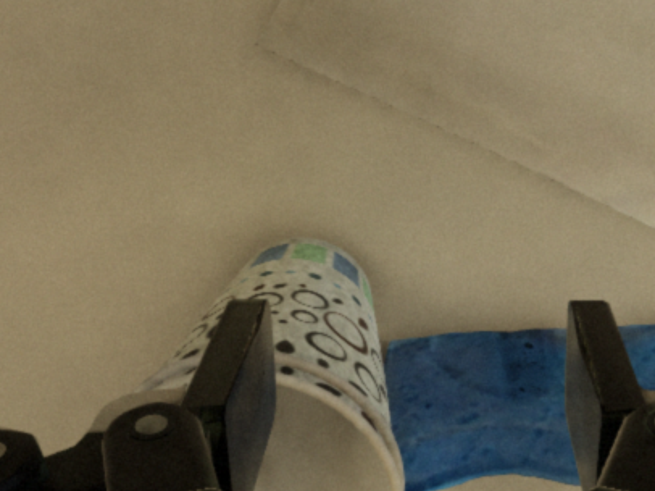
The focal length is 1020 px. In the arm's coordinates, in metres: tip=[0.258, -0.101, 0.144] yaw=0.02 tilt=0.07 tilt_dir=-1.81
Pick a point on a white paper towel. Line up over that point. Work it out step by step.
White paper towel: pixel (468, 21)
Spot straight below the gripper: (437, 54)
Offset right in the image ~ 0.011 m
Offset up in the image ~ 0.012 m
Image right, in the arm's axes = (cos(yaw), sin(yaw)) = (cos(0.02), sin(0.02)) = (1.000, 0.020)
Image up, in the arm's axes = (-sin(yaw), cos(yaw)) = (-0.020, 1.000)
Move = offset right * image right + offset up * image up = 0.011 * (1.000, 0.020) + 0.012 * (-0.020, 1.000) = (0.011, 0.012) m
Goal = tip + move = (0.258, -0.101) + (0.011, 0.012) = (0.269, -0.089) m
Length of the move = sqrt(0.011**2 + 0.012**2) = 0.016 m
Lined up before the move (within 0.02 m)? 0.016 < 0.02, so yes
